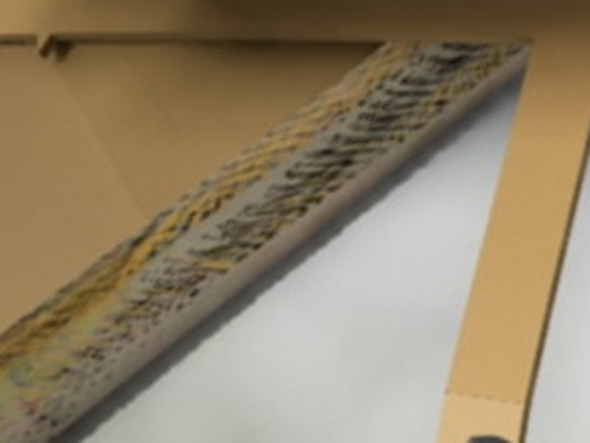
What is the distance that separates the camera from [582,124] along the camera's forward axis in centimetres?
25.3

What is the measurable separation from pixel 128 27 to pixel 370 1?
0.182 ft

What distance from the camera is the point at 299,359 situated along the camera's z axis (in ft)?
0.98

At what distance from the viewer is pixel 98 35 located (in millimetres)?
310

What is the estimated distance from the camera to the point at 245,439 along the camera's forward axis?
298 mm

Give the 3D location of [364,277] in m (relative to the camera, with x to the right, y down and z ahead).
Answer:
(0.014, 0.012, 0.301)

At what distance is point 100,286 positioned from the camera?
0.962 ft

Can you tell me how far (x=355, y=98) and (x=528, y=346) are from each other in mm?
72

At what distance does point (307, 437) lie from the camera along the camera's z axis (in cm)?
29.2

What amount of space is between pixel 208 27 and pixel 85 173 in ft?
0.13

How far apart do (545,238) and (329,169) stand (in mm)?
64

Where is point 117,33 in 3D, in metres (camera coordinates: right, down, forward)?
(-0.038, -0.041, 0.307)

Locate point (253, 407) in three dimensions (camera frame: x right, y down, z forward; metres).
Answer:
(-0.009, 0.039, 0.301)

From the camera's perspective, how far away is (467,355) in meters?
0.24

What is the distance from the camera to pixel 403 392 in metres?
0.29

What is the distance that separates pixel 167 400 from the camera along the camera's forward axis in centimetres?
31.1
